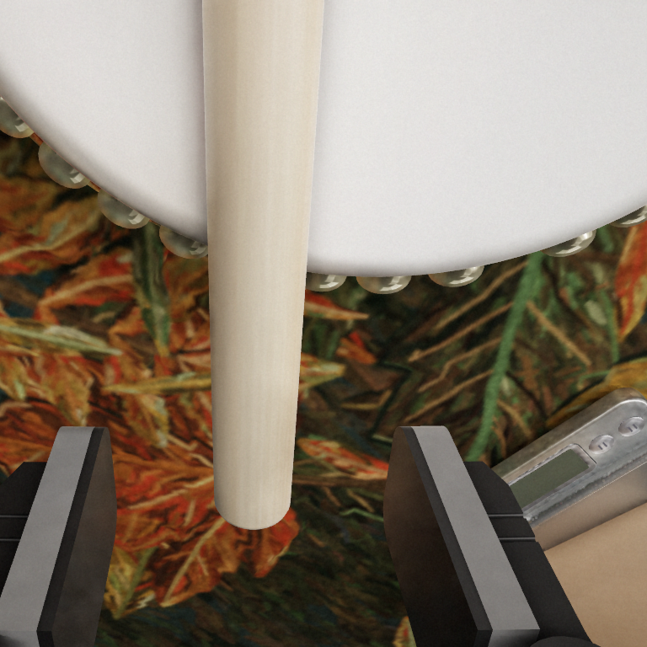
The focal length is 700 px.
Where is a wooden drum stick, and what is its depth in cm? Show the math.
Pixel: (262, 371)
Endpoints: (208, 264), (306, 264)
Size in the image = 306 − 208 = 98 px
Real size ≈ 1.5 cm
Distance from the camera = focal length × real size / size in the image = 700 × 1.5 / 98 = 10.7 cm
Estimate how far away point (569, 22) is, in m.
0.103
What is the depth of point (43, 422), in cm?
28.4
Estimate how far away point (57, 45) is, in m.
0.104
